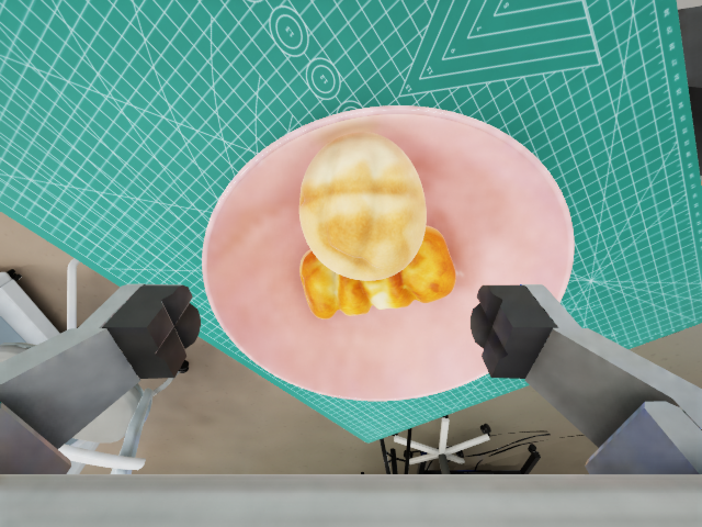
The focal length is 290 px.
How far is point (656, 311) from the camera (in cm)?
29.9
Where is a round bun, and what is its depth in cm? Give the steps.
Pixel: (357, 225)
Opposite edges: (363, 131), (363, 279)
Span in the image = 279 - 131 = 148 px
Actual span ≈ 7.9 cm
Depth = focal length * actual span / span in the image = 290 * 7.9 / 148 = 15.5 cm
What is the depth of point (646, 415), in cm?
4.6
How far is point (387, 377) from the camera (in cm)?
23.8
